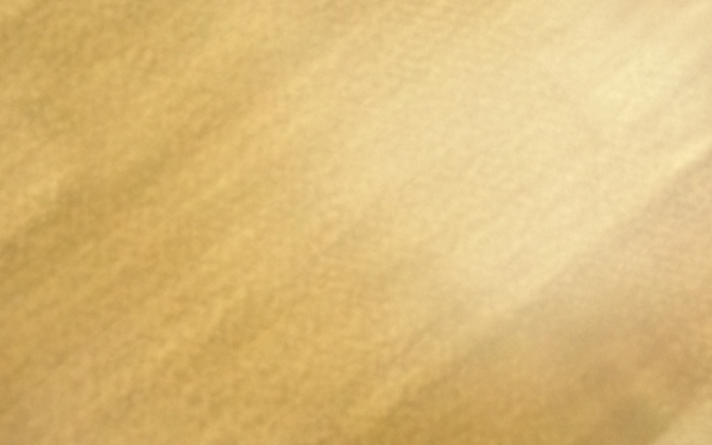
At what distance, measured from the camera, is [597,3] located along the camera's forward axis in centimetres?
19.2

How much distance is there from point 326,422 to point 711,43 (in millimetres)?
80

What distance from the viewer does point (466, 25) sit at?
191mm

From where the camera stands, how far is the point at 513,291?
0.604ft

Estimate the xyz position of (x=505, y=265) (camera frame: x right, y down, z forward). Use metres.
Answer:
(0.021, 0.006, 0.185)

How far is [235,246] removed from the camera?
7.28 inches

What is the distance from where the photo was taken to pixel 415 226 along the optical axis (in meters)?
0.19

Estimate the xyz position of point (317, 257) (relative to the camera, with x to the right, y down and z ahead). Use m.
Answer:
(-0.005, 0.005, 0.185)

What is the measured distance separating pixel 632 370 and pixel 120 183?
0.08 metres

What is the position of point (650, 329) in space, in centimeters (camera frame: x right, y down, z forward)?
(4.2, 1.5, 18.3)

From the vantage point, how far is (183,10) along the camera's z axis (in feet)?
0.63

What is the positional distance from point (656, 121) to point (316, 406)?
0.07 m

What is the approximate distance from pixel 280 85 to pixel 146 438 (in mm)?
54

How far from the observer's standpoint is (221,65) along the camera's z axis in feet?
0.62

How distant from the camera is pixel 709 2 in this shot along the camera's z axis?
192 mm

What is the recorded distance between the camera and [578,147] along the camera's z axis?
188mm

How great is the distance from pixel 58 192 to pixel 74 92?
0.01 m

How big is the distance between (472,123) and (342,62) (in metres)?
0.02
